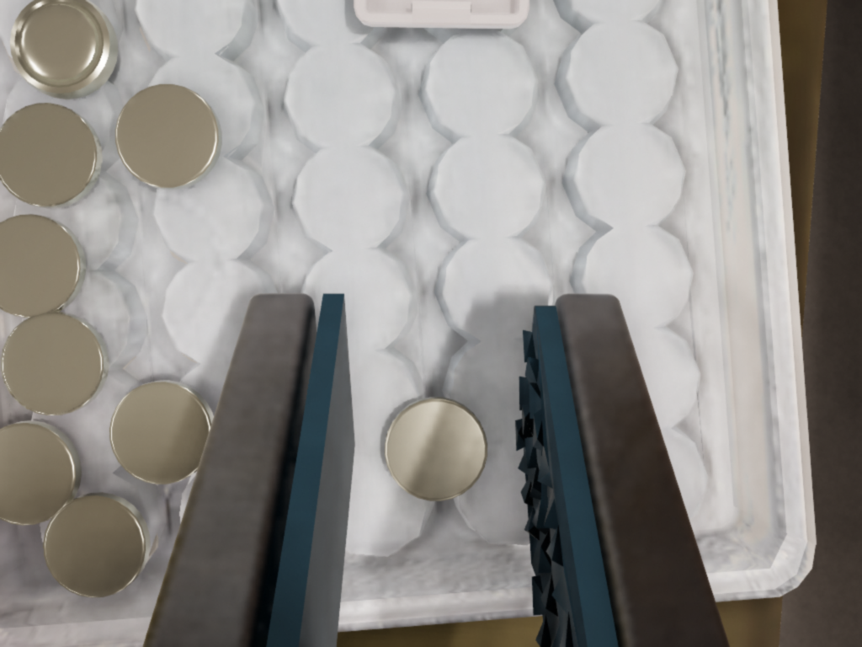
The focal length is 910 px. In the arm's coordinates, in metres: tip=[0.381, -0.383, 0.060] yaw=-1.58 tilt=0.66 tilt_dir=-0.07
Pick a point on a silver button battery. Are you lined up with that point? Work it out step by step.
Silver button battery: pixel (52, 143)
Going straight down, the gripper lands at: (428, 366)
Gap right in the picture ≈ -0.041 m
Gap up in the picture ≈ 0.025 m
Picture right, in the arm's axes = (cos(yaw), sin(yaw)) = (cos(-1.58), sin(-1.58)) = (-0.009, -1.000)
Picture up, in the arm's axes = (-sin(yaw), cos(yaw)) = (1.000, -0.009)
Move = gap right × picture right + gap up × picture up = -0.041 × (-0.009, -1.000) + 0.025 × (1.000, -0.009) = (0.025, 0.041) m
Goal = tip + move = (0.381, -0.383) + (0.025, 0.041) = (0.406, -0.342) m
Length of the move = √(0.025² + 0.041²) = 0.048 m
Lined up (within 0.02 m)? 0.048 ≥ 0.02, so no
